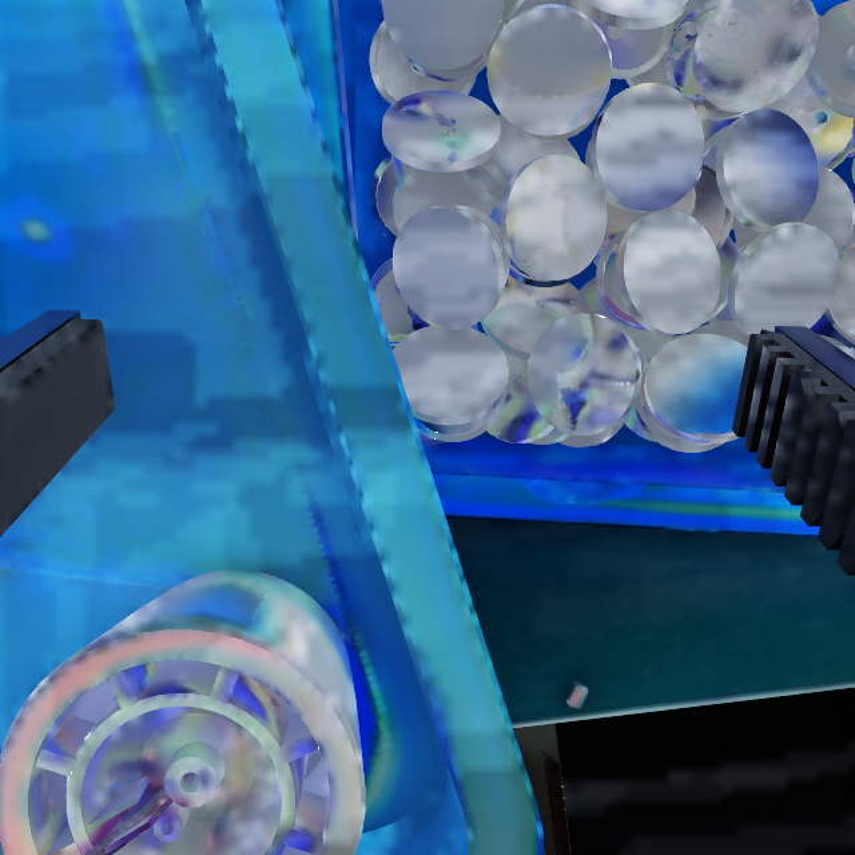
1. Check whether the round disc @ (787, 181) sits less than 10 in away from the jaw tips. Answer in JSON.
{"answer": true}
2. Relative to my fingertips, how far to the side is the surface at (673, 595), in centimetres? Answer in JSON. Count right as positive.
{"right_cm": 7.8}
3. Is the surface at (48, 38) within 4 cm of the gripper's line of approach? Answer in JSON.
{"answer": false}
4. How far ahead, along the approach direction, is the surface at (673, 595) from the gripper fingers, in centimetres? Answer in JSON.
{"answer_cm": 12.7}
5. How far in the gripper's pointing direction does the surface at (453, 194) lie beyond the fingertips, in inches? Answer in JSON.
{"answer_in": 5.8}
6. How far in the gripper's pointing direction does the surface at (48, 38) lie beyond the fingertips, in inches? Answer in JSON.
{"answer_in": 3.8}
